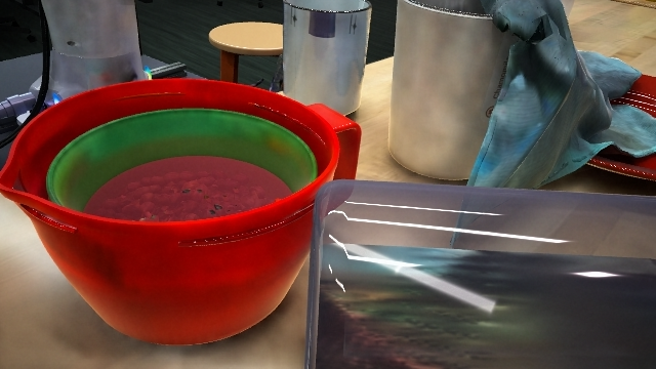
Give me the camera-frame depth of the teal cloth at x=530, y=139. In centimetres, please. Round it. 28 cm
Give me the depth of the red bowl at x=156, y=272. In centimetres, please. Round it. 18 cm
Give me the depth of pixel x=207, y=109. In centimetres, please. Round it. 29 cm
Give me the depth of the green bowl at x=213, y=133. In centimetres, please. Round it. 29 cm
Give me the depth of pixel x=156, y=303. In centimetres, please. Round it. 20 cm
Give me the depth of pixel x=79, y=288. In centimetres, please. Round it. 21 cm
